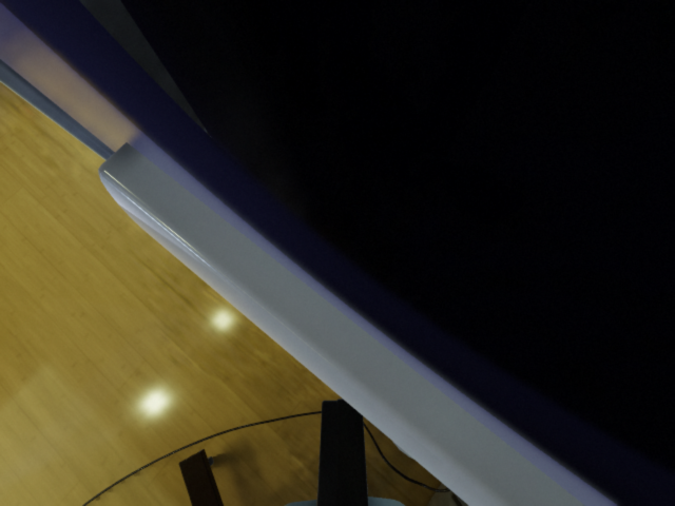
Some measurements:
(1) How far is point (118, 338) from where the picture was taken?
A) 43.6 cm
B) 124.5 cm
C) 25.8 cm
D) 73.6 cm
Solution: B)
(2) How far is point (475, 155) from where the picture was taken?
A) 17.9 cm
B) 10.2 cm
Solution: A)
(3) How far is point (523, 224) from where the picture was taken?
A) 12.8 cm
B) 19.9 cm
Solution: B)
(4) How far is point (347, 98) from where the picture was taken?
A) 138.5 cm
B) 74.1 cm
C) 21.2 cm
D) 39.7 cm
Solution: C)
